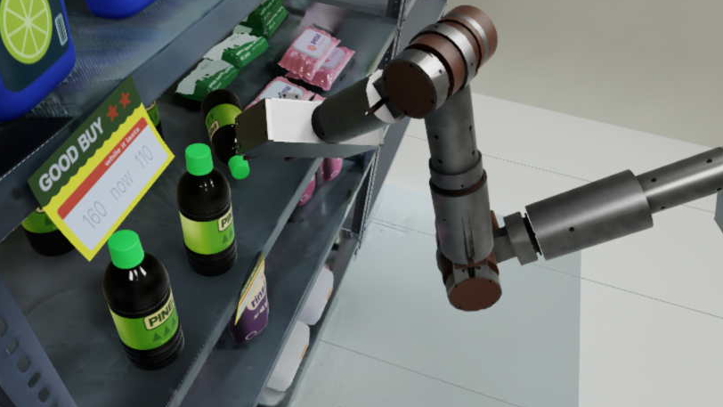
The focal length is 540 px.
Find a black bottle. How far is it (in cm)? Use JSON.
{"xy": [205, 235], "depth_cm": 66.8}
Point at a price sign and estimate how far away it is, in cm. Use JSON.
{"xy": [118, 166], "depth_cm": 35.1}
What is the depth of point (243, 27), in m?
1.194
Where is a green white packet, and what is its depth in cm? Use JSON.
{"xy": [220, 69], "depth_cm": 105.1}
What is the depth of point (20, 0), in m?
0.286
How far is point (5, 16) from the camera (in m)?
0.278
